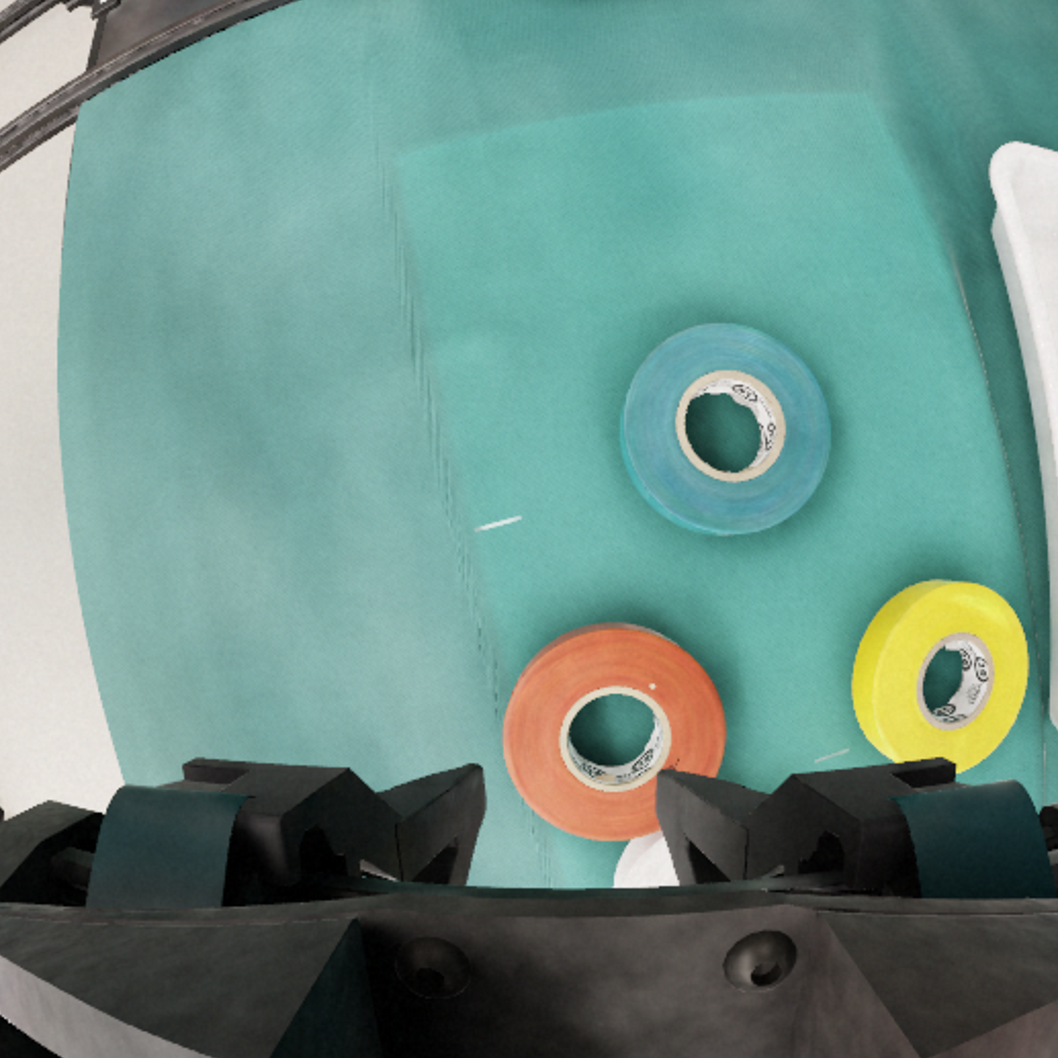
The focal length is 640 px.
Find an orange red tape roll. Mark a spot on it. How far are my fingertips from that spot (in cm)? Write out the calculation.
Where the fingertips would meet: pixel (571, 795), depth ≈ 14.1 cm
Orange red tape roll: pixel (547, 790), depth ≈ 20.6 cm
Forward = object depth − fingertip depth = 20.6 − 14.1 = 6.5 cm
Right of the fingertips ≈ -0.8 cm
Down from the fingertips ≈ 2.4 cm
Straight-line distance = √(forward² + right² + down²) = √(6.5² + (-0.8)² + 2.4²) = 7.0 cm
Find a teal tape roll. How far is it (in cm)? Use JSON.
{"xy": [795, 404], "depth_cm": 20.6}
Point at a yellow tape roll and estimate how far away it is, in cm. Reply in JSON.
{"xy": [995, 649], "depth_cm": 20.7}
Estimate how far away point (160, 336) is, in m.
0.243
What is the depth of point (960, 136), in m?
0.236
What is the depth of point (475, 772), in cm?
13.7
